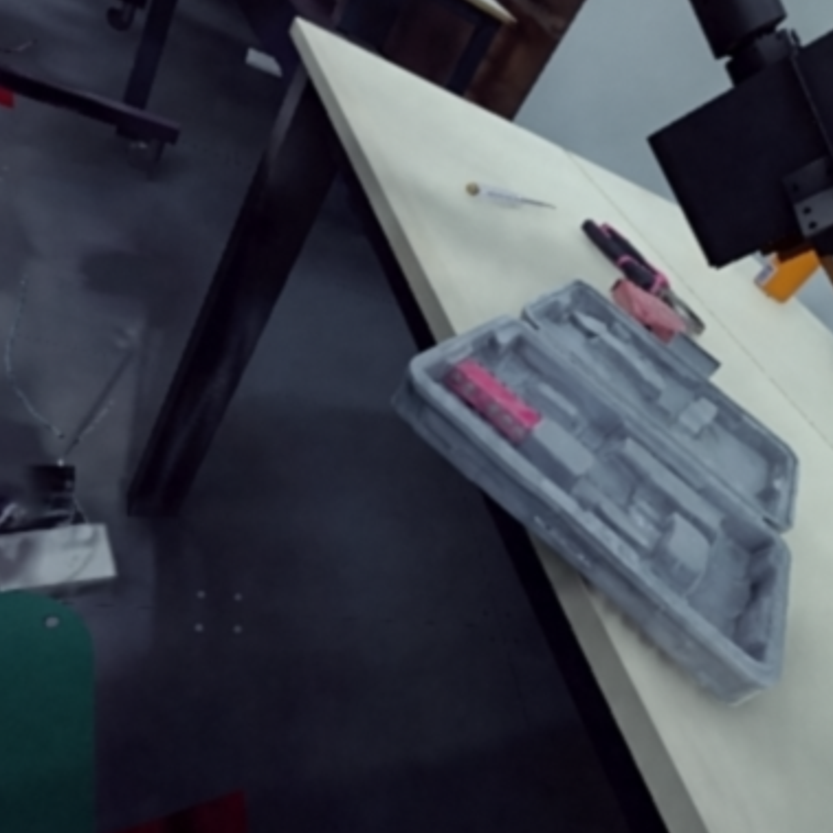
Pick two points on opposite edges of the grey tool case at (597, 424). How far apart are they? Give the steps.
Actual size ≈ 19.8 cm
Edge pixels: (483, 323), (788, 593)
Size in the image = √((788 - 483)² + (593 - 323)²) = 407 px
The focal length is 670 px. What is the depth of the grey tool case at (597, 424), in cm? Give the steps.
Depth = focal length × actual size / size in the image = 670 × 19.8 / 407 = 32.6 cm
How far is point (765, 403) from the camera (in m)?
0.590
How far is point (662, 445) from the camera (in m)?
0.362
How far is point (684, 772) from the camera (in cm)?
23.4
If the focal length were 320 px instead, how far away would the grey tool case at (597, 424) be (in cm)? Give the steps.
Depth = focal length × actual size / size in the image = 320 × 19.8 / 407 = 15.6 cm
